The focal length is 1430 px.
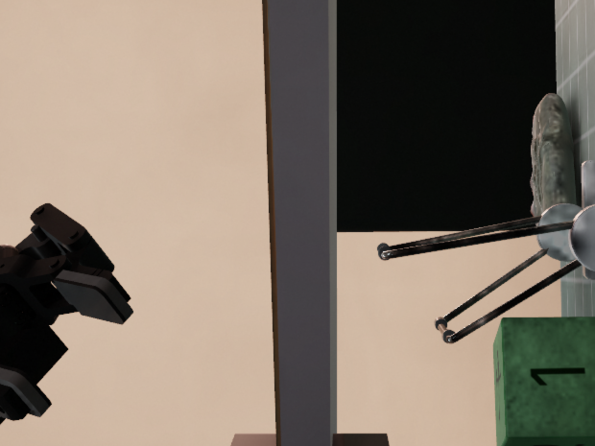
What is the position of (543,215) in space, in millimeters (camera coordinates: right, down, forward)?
(148, -5, 857)

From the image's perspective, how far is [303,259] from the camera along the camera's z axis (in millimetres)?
124

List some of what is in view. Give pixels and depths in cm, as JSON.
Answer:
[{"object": "metal wire rack", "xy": [590, 225], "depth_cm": 71.2}, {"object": "crumpled container", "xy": [559, 145], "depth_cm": 95.5}, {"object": "green cube", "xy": [547, 386], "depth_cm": 83.9}]

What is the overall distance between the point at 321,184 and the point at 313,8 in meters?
0.016

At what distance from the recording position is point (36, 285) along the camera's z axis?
0.656 m

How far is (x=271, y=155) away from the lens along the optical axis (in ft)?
0.421

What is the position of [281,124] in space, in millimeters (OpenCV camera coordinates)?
(-1, -8, 117)

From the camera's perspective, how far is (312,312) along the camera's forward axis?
0.127 m

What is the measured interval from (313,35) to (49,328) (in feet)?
2.183

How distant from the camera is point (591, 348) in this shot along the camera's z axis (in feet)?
2.768

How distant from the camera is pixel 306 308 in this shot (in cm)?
12.6

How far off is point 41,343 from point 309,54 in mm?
664

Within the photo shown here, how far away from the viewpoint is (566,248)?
856 mm

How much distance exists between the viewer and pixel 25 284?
0.650m
